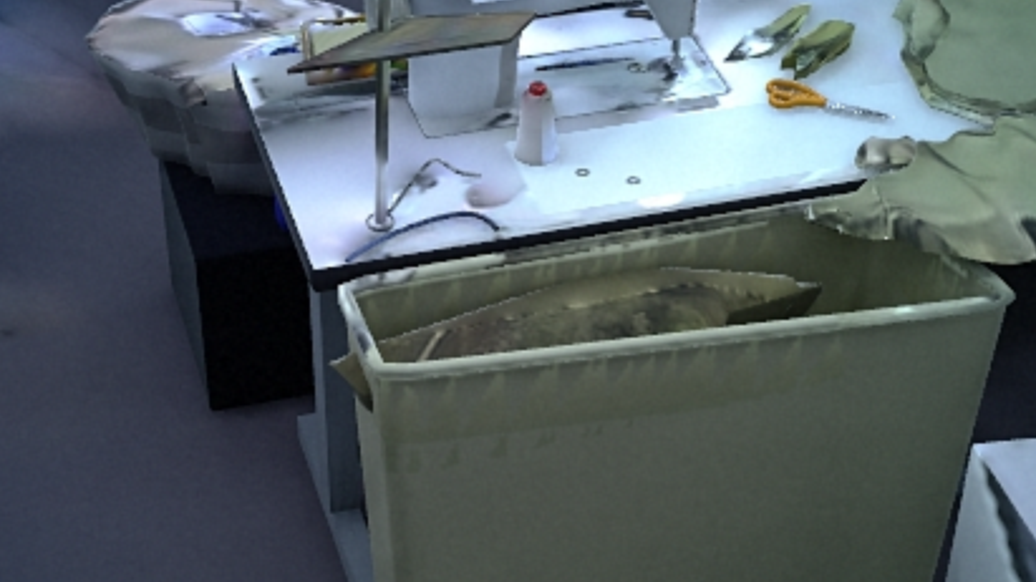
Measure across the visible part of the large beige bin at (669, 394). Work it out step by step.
Actual span ≈ 87.6 cm
Opposite edges: (368, 514), (977, 410)
Apparent span = √((977 − 368)² + (514 − 410)²) = 618 px
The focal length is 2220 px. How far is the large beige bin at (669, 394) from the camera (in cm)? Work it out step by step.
Distance = focal length × actual span / apparent span = 2220 × 87.6 / 618 = 314.7 cm
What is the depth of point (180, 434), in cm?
388.4
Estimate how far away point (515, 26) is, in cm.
291.6
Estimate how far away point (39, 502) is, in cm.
374.5
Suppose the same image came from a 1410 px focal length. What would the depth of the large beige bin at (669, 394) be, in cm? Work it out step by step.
Distance = focal length × actual span / apparent span = 1410 × 87.6 / 618 = 199.9 cm
